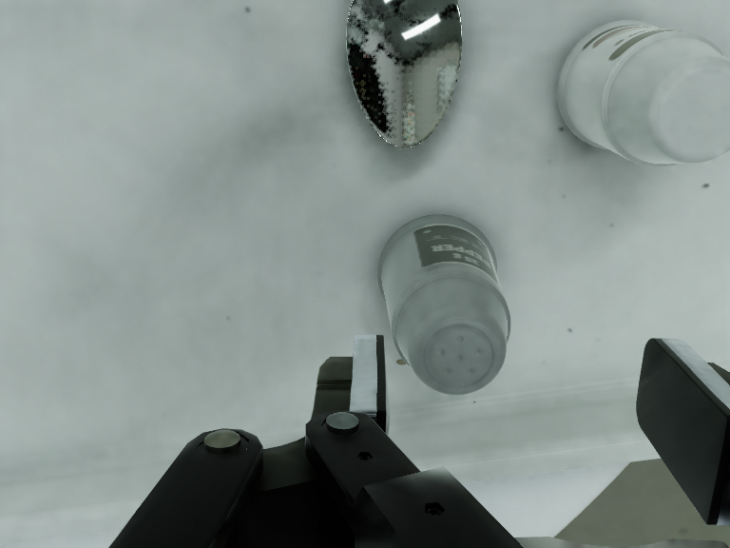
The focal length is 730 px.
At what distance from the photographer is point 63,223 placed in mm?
272

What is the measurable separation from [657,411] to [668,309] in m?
0.142

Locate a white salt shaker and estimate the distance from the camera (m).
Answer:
[630, 88], 0.201 m

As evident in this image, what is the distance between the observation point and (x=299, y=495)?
111mm

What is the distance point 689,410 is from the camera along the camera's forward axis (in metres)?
0.138

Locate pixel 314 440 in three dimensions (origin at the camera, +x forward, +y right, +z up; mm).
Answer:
(114, -8, -26)

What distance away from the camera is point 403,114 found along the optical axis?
23.9 centimetres

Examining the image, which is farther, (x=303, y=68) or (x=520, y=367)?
(x=520, y=367)

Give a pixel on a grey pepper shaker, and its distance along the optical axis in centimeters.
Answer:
[459, 303], 20.9 centimeters

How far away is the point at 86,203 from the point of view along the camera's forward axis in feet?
0.885

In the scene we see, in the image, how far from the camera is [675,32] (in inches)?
8.11

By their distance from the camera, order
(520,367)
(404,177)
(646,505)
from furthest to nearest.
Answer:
(646,505) > (520,367) > (404,177)

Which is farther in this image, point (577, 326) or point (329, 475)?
point (577, 326)

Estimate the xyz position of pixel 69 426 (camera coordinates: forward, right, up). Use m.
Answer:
(0.302, -0.121, -0.063)

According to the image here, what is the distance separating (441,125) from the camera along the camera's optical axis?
0.851 feet

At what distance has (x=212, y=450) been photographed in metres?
0.110

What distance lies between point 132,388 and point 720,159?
24.0 cm

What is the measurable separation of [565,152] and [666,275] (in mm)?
63

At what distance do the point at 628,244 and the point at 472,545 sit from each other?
0.214m
